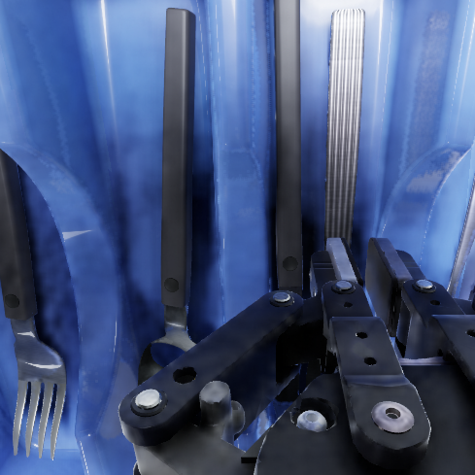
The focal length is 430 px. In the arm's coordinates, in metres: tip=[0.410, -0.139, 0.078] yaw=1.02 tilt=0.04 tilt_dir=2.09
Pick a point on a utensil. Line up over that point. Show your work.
Utensil: at (178, 151)
Spot straight below the gripper: (348, 246)
Error right in the image ~ -0.068 m
Error up in the image ~ 0.042 m
Image right, in the arm's axes = (cos(yaw), sin(yaw)) = (cos(1.02), sin(1.02)) = (0.523, 0.852)
Image up, in the arm's axes = (-sin(yaw), cos(yaw)) = (-0.852, 0.523)
Move = error right * image right + error up * image up = -0.068 * (0.523, 0.852) + 0.042 * (-0.852, 0.523) = (-0.071, -0.036) m
Goal = tip + move = (0.410, -0.139) + (-0.071, -0.036) = (0.339, -0.175) m
Length of the move = sqrt((-0.071)**2 + (-0.036)**2) = 0.080 m
Lined up to begin with (within 0.02 m)? 0.080 >= 0.02, so no
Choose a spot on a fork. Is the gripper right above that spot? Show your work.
Fork: at (10, 252)
Spot straight below the gripper: (348, 246)
Error right in the image ~ -0.143 m
Error up in the image ~ 0.001 m
Image right, in the arm's axes = (cos(yaw), sin(yaw)) = (cos(1.02), sin(1.02)) = (0.523, 0.852)
Image up, in the arm's axes = (-sin(yaw), cos(yaw)) = (-0.852, 0.523)
Move = error right * image right + error up * image up = -0.143 * (0.523, 0.852) + 0.001 * (-0.852, 0.523) = (-0.076, -0.121) m
Goal = tip + move = (0.410, -0.139) + (-0.076, -0.121) = (0.334, -0.260) m
Length of the move = sqrt((-0.076)**2 + (-0.121)**2) = 0.143 m
Lined up (within 0.02 m)? 0.143 >= 0.02, so no
